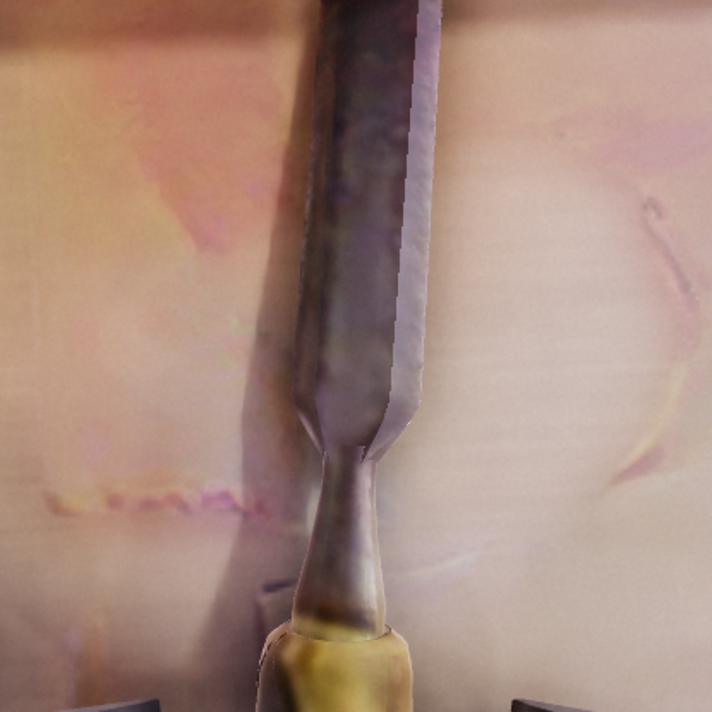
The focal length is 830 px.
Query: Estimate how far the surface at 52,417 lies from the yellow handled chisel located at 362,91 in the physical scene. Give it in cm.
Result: Around 8.5 cm.
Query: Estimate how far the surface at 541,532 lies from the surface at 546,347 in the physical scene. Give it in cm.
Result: Around 3.5 cm.
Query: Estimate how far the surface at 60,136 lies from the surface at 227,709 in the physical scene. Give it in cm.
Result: Around 11.4 cm.
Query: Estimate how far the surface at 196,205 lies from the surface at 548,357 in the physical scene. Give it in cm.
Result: Around 7.4 cm.
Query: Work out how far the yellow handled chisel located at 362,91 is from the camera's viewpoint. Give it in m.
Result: Around 0.150 m.
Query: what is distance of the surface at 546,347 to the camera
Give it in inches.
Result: Around 6.2 in.
